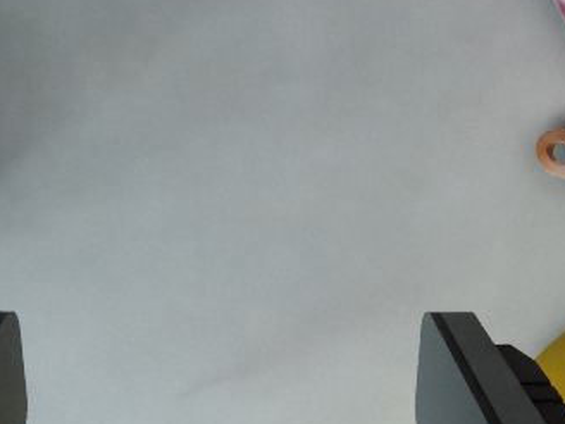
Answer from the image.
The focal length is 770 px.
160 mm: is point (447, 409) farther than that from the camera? nope
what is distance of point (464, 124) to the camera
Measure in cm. 23.1
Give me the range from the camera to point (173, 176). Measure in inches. 9.0
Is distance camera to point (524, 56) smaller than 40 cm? yep
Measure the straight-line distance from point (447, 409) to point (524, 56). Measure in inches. 5.8
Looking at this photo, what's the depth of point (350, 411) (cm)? 26.3
